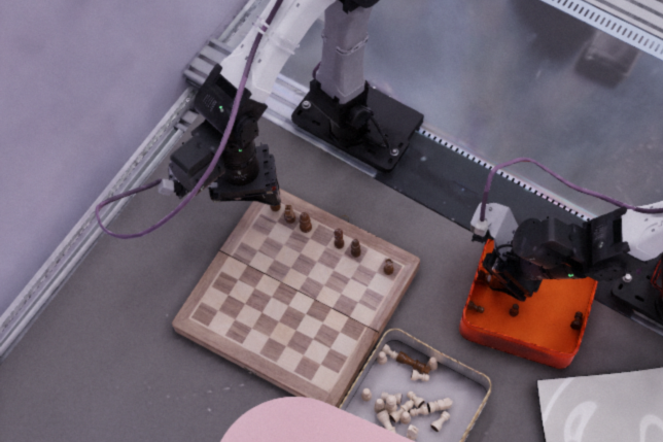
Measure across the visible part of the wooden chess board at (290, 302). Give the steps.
True size ≈ 30.1 cm
Edge pixels: (250, 373), (341, 215)
Apparent size = √((341 − 250)² + (373 − 215)²) = 182 px
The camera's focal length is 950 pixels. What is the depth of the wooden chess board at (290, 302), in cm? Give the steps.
Distance = focal length × true size ÷ apparent size = 950 × 30.1 ÷ 182 = 157.1 cm
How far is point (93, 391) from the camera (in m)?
1.461
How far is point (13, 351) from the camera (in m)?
1.480
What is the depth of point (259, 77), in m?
1.235
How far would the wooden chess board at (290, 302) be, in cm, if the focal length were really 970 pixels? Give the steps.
Distance = focal length × true size ÷ apparent size = 970 × 30.1 ÷ 182 = 160.4 cm
